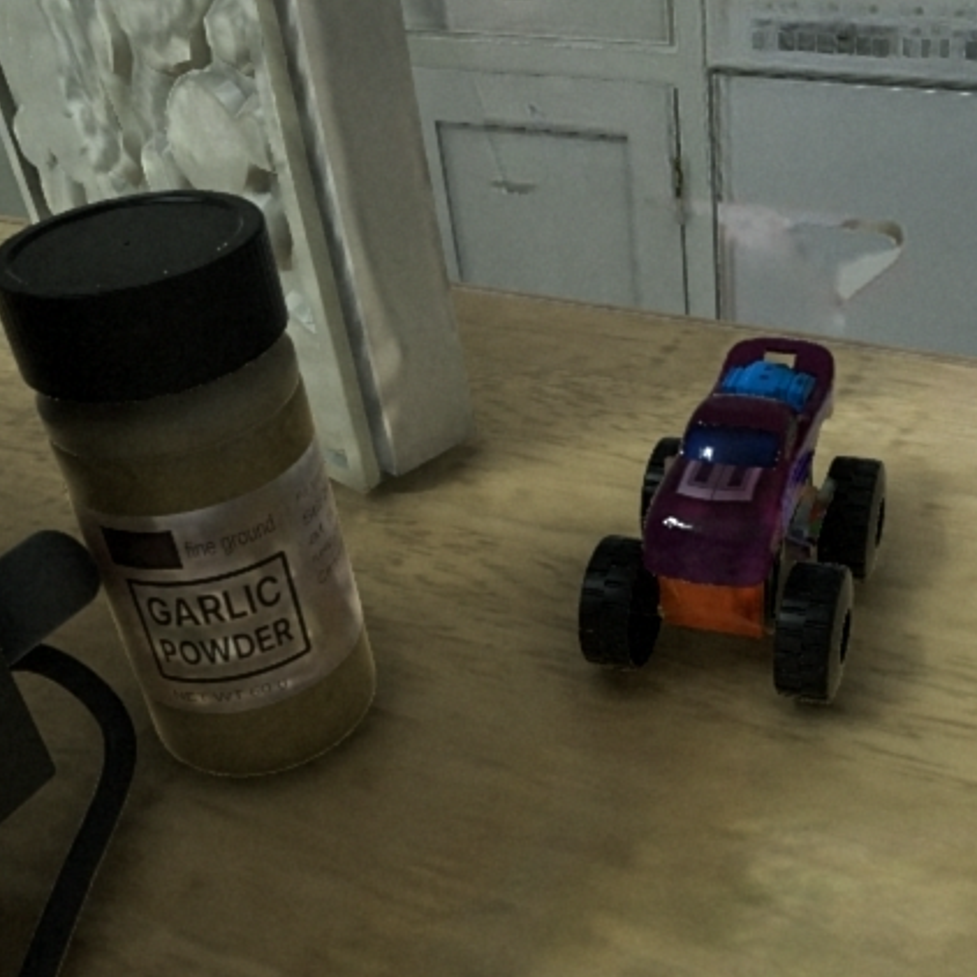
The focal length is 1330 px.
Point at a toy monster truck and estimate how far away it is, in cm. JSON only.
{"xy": [744, 494], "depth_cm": 25.0}
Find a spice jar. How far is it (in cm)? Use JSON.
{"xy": [221, 586], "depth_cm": 23.3}
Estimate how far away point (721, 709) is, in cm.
26.6
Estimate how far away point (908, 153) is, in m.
1.227
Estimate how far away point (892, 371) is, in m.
0.375
